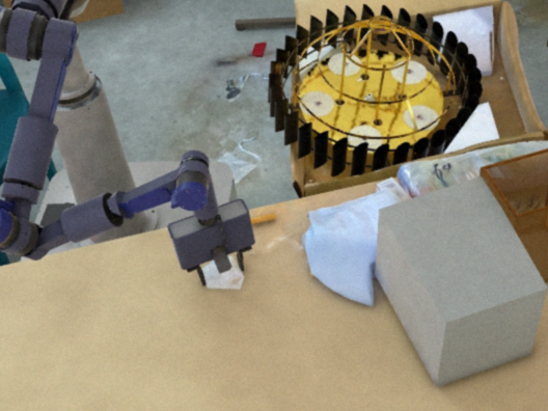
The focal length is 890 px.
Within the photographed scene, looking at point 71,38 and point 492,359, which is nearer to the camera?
point 492,359

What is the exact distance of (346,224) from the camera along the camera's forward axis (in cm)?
173.8

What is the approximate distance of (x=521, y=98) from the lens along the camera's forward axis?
2022 mm

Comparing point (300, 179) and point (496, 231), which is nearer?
point (496, 231)

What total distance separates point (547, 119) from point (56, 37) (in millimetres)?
2087

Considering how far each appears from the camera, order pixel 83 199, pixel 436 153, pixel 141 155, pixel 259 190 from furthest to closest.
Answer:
pixel 141 155 → pixel 259 190 → pixel 83 199 → pixel 436 153

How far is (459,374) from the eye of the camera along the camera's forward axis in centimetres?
151.2

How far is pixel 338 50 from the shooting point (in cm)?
234.3

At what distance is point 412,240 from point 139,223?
1202 millimetres

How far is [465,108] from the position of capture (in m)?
2.029

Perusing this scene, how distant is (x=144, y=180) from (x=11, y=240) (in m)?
1.202

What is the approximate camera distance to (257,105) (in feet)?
11.268

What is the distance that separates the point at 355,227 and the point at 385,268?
13.7 centimetres

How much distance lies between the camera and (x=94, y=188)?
238.5 centimetres

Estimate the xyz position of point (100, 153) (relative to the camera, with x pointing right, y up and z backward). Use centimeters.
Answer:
(-45.6, 13.7, -231.6)

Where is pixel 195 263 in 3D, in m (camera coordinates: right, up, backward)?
(-0.146, -0.108, -1.660)

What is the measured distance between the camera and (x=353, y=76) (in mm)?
2217
